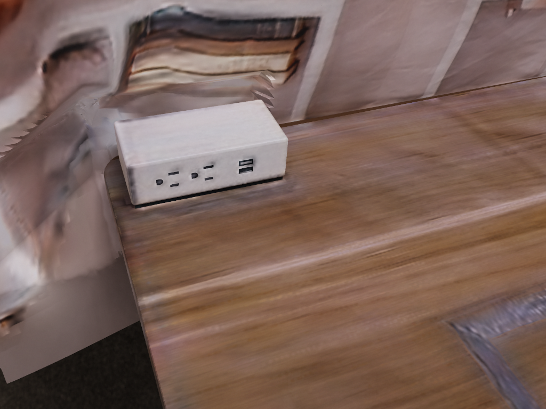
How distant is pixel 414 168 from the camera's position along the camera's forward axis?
1.768ft

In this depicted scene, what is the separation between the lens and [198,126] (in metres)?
0.49

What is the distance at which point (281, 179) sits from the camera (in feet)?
1.69

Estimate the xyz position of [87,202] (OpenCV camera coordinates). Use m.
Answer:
(-0.178, -0.002, 0.531)

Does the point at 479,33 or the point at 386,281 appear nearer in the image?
the point at 386,281

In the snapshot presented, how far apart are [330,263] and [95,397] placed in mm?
1005

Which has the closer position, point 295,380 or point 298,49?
point 295,380

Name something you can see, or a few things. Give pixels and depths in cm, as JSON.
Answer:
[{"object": "white power outlet box", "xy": [239, 144], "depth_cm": 47.1}]

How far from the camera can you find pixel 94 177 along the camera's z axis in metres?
0.54

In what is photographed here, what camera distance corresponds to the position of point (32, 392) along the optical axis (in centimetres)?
125.2

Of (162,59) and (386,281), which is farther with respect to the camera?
(162,59)

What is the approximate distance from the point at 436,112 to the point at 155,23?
12.80 inches

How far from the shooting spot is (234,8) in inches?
17.71

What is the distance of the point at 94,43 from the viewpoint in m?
0.40

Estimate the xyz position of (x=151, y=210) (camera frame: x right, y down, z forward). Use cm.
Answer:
(-10.4, 0.5, 47.3)

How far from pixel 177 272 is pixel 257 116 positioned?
165 millimetres

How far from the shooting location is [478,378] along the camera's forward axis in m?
0.38

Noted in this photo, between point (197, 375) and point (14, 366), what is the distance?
266 millimetres
